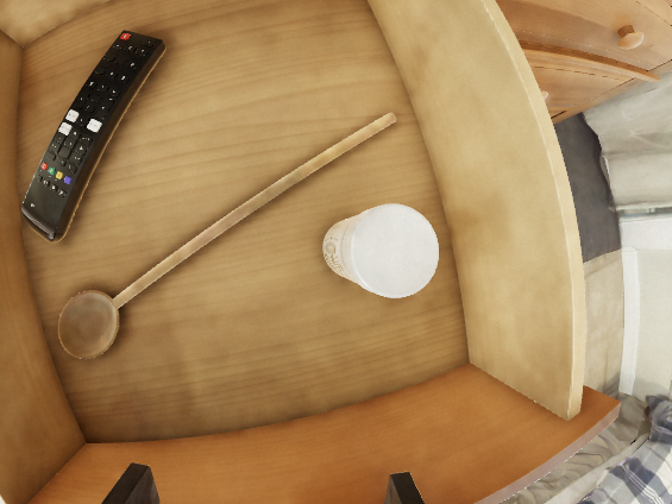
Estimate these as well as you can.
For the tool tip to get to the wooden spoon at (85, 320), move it 14 centimetres to the left, 3 centimetres up and 10 centimetres forward.
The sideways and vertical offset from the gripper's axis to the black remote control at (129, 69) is 11 centimetres to the left and 21 centimetres up.
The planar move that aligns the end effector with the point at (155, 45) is 9 centimetres to the left and 23 centimetres up.
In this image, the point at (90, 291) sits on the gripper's left.
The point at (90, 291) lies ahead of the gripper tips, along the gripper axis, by 9 centimetres.
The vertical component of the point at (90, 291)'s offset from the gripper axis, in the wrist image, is 6 centimetres up.
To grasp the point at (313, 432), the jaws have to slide right.
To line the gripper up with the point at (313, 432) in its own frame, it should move 2 centimetres to the right and 3 centimetres down.
